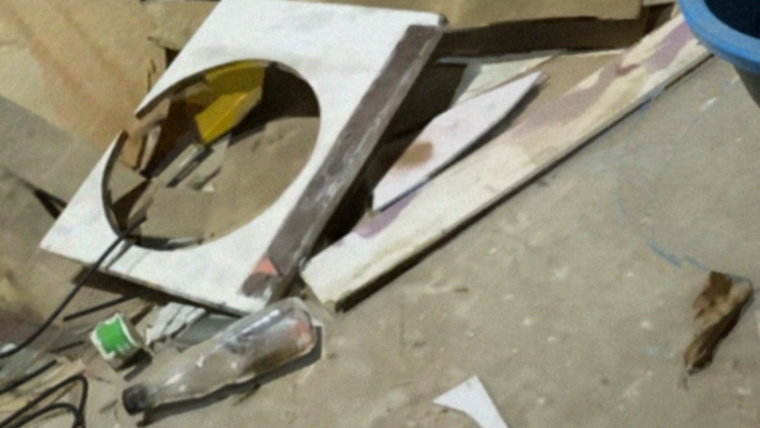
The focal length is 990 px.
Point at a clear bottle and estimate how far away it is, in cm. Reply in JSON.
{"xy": [293, 339], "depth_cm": 98.4}
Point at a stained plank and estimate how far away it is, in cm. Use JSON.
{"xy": [464, 206], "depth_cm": 105.6}
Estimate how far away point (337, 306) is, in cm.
103.9
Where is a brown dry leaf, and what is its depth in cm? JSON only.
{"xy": [723, 293], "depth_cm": 78.2}
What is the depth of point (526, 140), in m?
1.098
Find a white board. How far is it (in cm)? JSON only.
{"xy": [262, 253], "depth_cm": 114.5}
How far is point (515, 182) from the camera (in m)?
1.042
